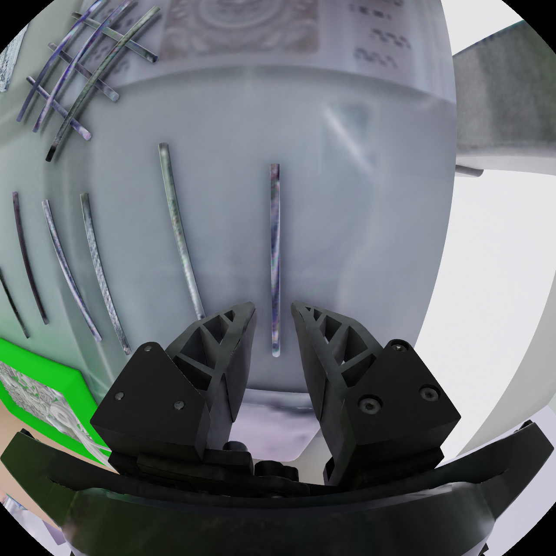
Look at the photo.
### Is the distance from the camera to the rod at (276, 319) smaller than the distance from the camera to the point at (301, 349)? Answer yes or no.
no

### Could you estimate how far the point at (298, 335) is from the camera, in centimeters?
10.4 cm

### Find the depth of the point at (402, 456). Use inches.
1.5 in

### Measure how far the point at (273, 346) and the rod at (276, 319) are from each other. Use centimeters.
2.1 cm

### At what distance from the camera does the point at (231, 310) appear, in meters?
0.110 m

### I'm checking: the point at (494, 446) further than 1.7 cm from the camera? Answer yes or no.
yes

